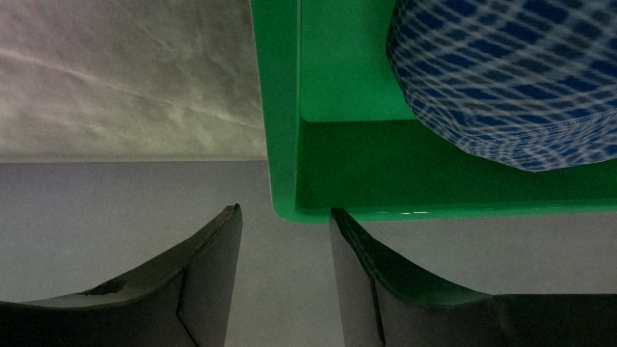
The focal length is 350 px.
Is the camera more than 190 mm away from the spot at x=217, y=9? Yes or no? no
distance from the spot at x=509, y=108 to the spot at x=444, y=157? 76 mm
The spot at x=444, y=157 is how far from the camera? 193 mm
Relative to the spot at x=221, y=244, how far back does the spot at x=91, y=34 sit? 35 mm
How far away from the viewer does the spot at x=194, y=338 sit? 92 mm
